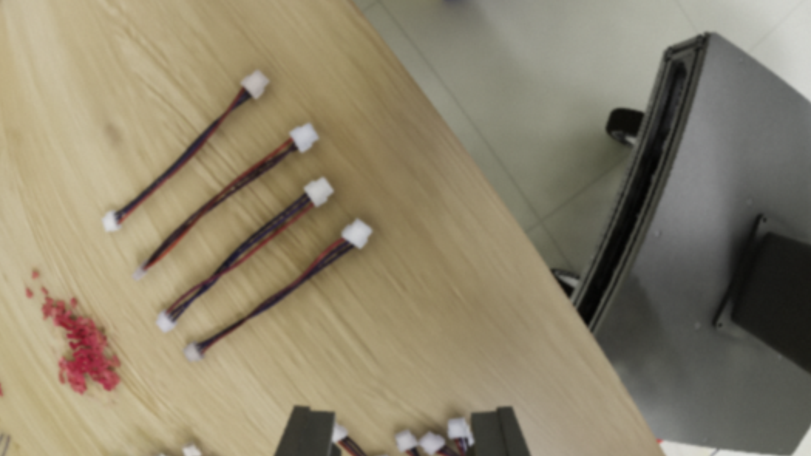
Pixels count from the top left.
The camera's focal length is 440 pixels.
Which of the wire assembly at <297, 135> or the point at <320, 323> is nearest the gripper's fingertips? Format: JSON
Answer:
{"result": "point at <320, 323>"}
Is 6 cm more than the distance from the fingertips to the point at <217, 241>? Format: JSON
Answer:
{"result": false}
